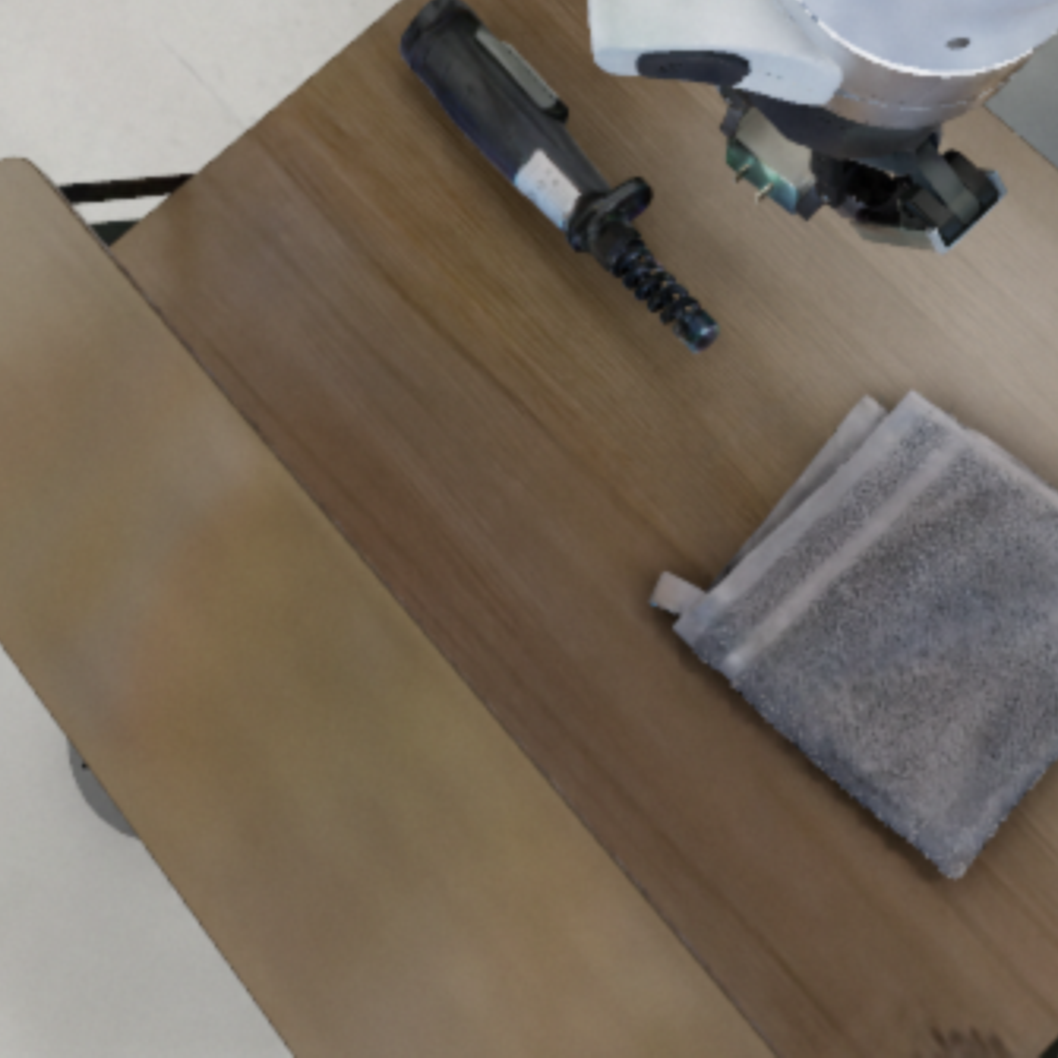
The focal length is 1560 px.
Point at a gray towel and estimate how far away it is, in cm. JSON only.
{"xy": [901, 661], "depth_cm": 74.2}
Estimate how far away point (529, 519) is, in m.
0.814
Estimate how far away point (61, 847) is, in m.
1.500
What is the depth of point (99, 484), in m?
0.717
